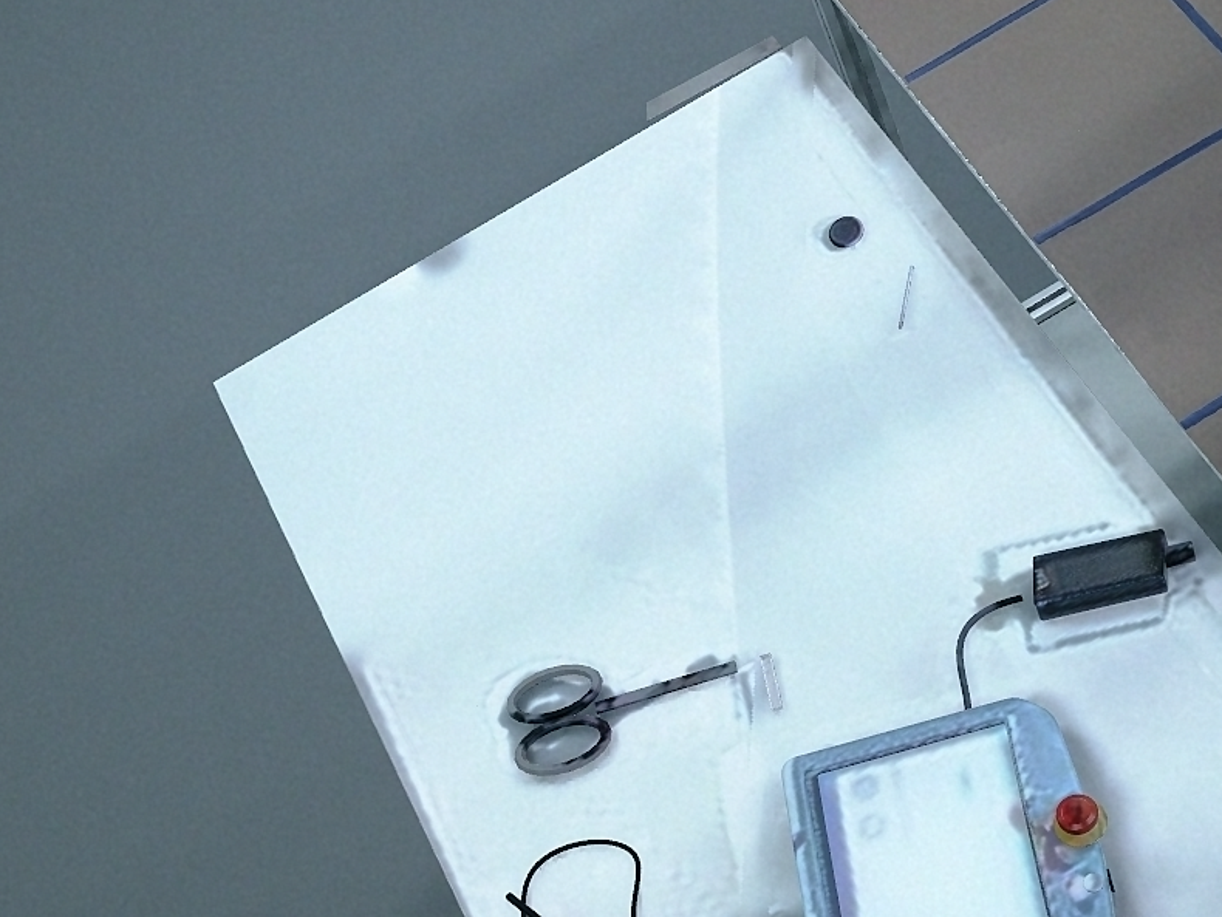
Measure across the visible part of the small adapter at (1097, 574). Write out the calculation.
Real span ≈ 13.2 cm
Edge pixels: (1033, 589), (1195, 553)
Span in pixels = √((1195 - 1033)² + (589 - 553)²) = 166 px
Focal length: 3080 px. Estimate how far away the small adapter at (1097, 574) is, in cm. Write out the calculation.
Distance from the camera = focal length × real span / span in pixels = 3080 × 13.2 / 166 = 244.9 cm
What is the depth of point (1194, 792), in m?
2.36
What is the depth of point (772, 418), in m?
2.69
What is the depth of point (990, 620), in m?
2.50
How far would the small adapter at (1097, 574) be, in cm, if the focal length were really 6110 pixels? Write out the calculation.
Distance from the camera = focal length × real span / span in pixels = 6110 × 13.2 / 166 = 485.9 cm
